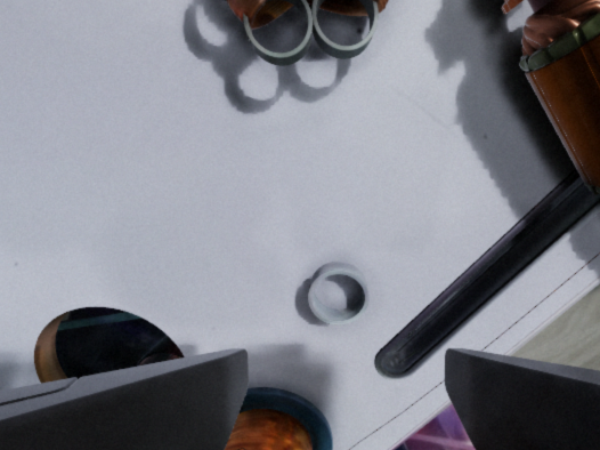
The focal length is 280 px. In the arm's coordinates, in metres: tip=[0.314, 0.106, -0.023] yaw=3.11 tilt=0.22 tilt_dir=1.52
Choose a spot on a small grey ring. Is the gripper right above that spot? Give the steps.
Small grey ring: pixel (338, 315)
Spot straight below the gripper: (341, 265)
Error right in the picture ≈ -0.001 m
Error up in the picture ≈ -0.023 m
Picture right, in the arm's axes = (cos(yaw), sin(yaw)) = (cos(3.11), sin(3.11)) = (-1.000, 0.032)
Picture up, in the arm's axes = (-sin(yaw), cos(yaw)) = (-0.032, -1.000)
Move = error right · picture right + error up · picture up = -0.001 · (-1.000, 0.032) + (-0.023) · (-0.032, -1.000) = (0.002, 0.023) m
Target = tip + move = (0.314, 0.106) + (0.002, 0.023) = (0.316, 0.129) m
Distance to move = √(0.002² + 0.023²) = 0.023 m
Lined up (within 0.02 m)? 0.023 ≥ 0.02, so no
